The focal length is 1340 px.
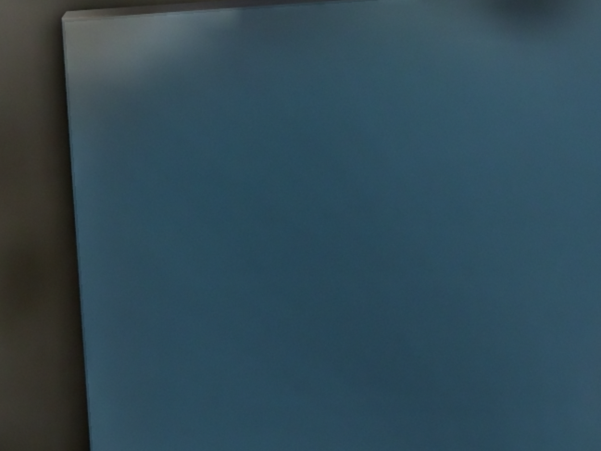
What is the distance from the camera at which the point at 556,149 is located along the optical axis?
0.08 m

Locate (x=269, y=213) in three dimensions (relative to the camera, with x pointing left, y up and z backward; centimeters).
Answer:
(0.2, 0.1, -8.1)

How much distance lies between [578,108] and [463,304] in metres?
0.01

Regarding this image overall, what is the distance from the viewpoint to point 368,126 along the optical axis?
0.257 feet

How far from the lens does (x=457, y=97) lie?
0.255ft

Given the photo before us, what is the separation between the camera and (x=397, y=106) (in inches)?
3.07

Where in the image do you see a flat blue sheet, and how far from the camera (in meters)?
[469,328], 0.084 meters

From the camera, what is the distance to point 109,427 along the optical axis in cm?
8.7

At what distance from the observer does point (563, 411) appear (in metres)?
0.09

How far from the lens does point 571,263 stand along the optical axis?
0.08m

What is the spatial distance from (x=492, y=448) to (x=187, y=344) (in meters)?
0.02

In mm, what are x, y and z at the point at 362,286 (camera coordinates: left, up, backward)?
(-4, -4, -83)

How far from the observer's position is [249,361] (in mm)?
85
